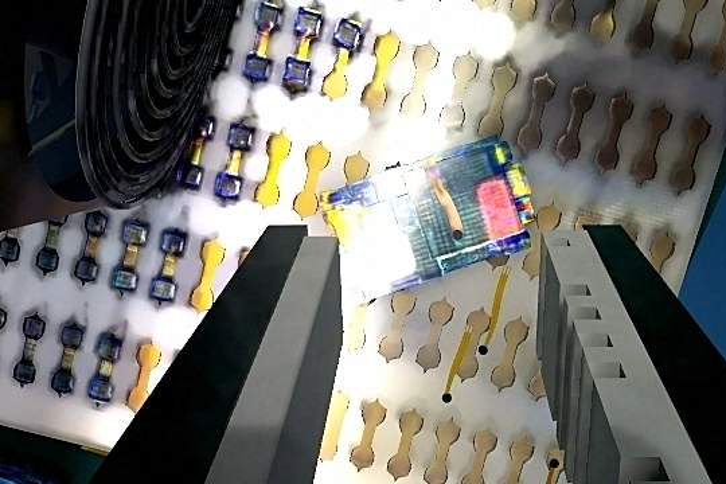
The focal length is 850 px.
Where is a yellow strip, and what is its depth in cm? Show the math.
Pixel: (468, 332)
Edge pixels: (445, 403), (469, 325)
Size in pixels = √((469 − 445)² + (403 − 325)²) = 82 px
Real size ≈ 3.2 cm
Depth = focal length × real size / size in pixels = 850 × 3.2 / 82 = 33.2 cm
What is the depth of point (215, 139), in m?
0.317
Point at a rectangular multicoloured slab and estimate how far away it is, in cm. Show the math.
Pixel: (379, 225)
Edge pixels: (413, 162), (449, 271)
Size in pixels = √((449 − 413)² + (271 − 162)²) = 115 px
Real size ≈ 4.3 cm
Depth = focal length × real size / size in pixels = 850 × 4.3 / 115 = 31.8 cm
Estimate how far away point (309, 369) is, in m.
0.058
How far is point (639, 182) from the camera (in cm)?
32.0
